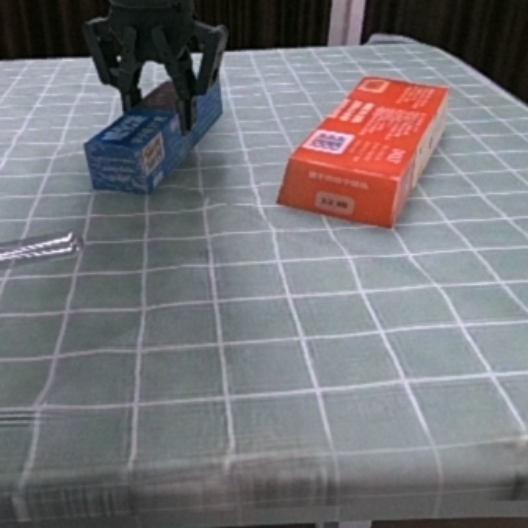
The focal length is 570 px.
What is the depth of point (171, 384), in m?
0.305
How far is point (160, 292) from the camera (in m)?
0.375
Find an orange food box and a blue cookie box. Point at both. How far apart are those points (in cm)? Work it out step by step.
Orange food box: at (334, 171), depth ≈ 43.4 cm
Blue cookie box: at (143, 165), depth ≈ 47.5 cm
Difference in the image plane ≈ 15.1 cm
Depth difference = 47.5 − 43.4 = 4.1 cm
Straight-line distance = √(difference in the image plane² + depth difference²) = √(15.1² + 4.1²) = 15.6 cm
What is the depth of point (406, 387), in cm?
30.0
